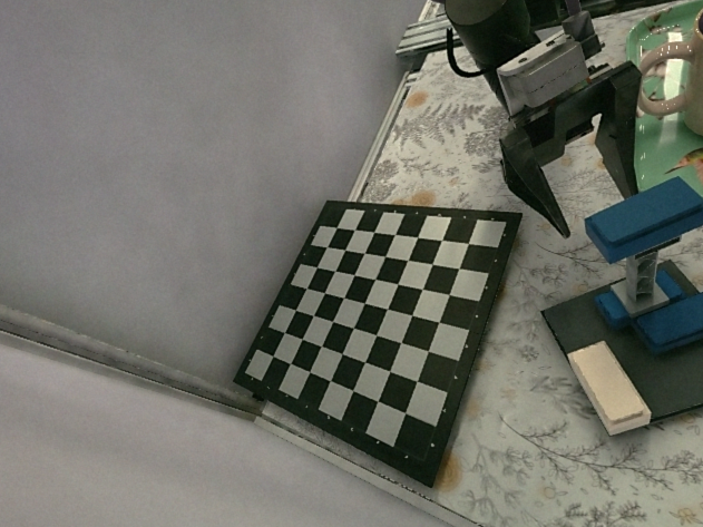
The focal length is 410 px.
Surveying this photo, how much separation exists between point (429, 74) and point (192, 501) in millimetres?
762

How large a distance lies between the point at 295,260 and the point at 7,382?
1.412ft

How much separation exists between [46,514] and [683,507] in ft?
1.353

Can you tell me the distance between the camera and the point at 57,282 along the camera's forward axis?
410 millimetres

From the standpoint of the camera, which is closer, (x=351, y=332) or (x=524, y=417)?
(x=524, y=417)

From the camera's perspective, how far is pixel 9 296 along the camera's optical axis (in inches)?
14.99

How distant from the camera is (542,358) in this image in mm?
416

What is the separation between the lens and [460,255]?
49.8cm

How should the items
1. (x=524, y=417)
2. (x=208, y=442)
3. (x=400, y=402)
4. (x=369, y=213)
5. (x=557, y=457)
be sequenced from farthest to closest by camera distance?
1. (x=369, y=213)
2. (x=400, y=402)
3. (x=524, y=417)
4. (x=557, y=457)
5. (x=208, y=442)

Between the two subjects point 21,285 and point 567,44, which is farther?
point 21,285

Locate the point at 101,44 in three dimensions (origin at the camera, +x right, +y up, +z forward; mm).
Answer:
(-256, 225, 419)

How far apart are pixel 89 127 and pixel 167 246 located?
149 mm

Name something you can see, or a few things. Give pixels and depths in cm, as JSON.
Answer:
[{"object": "pale pink block", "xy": [601, 378], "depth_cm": 33.6}, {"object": "blue toy brick", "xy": [671, 334], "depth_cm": 34.3}, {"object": "blue building block", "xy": [617, 238], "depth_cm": 27.2}, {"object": "grey toy lattice tower", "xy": [644, 285], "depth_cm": 34.3}]

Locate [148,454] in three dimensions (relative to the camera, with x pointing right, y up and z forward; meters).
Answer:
(-0.104, -0.098, 0.210)

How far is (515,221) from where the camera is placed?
485 millimetres

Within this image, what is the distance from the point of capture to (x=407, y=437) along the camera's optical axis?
0.422 metres

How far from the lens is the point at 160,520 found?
138 mm

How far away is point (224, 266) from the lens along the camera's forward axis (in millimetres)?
565
